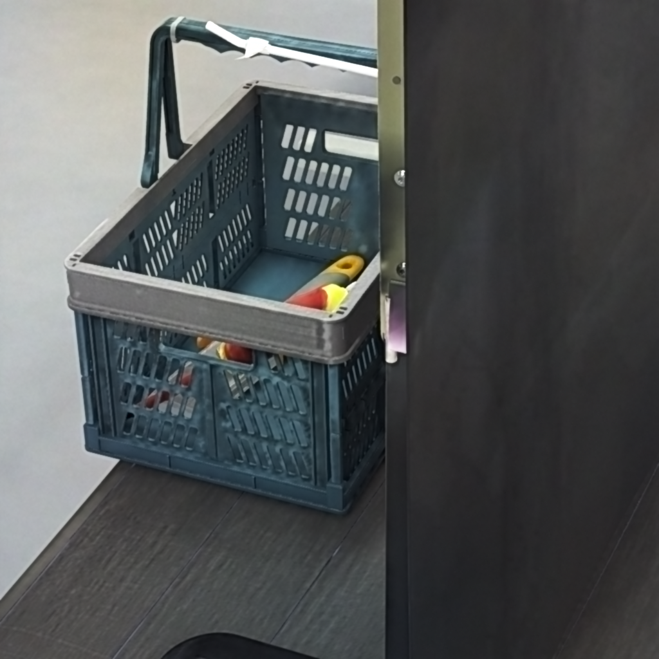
* **the spot at 481,195 or the basket located at 293,456 in front:** The spot at 481,195
* **depth to the spot at 40,641:** 1.24 metres
* **nearer the camera, the spot at 165,220 or the spot at 642,85:** The spot at 642,85
* **lens-to-spot at 262,238 distance:** 1.61 metres
* **the spot at 177,298 camera depth:** 1.30 metres
* **the spot at 331,290 depth estimate:** 1.32 metres
